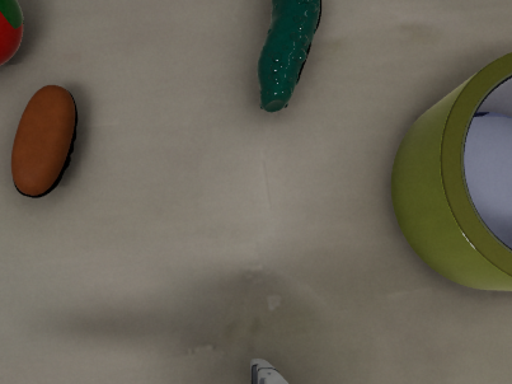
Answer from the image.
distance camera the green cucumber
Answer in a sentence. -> The depth is 7 inches.
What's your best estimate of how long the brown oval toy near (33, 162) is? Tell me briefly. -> 2 inches end to end.
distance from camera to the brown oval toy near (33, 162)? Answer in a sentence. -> The depth is 7 inches.
